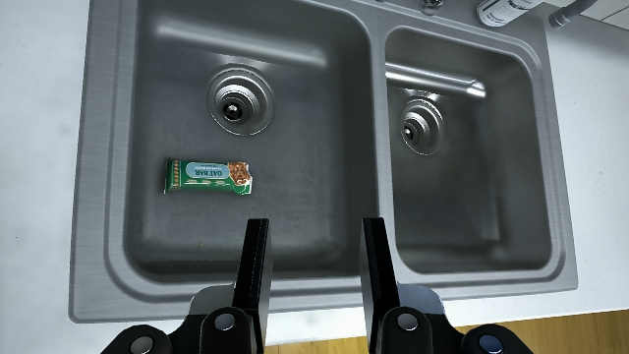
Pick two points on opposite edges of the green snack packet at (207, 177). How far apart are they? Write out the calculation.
Real size ≈ 12.9 cm
Edges: (166, 174), (251, 181)
Size in the image = √((251 − 166)² + (181 − 174)²) = 85 px
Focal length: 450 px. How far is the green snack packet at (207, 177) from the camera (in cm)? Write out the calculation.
Distance from the camera = focal length × real size ÷ size in the image = 450 × 12.9 ÷ 85 = 68.3 cm
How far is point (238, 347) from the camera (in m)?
0.10
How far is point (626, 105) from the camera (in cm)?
100.7
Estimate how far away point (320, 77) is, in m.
0.81
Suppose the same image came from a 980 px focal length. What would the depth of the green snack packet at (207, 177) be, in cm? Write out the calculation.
Distance from the camera = focal length × real size ÷ size in the image = 980 × 12.9 ÷ 85 = 148.7 cm
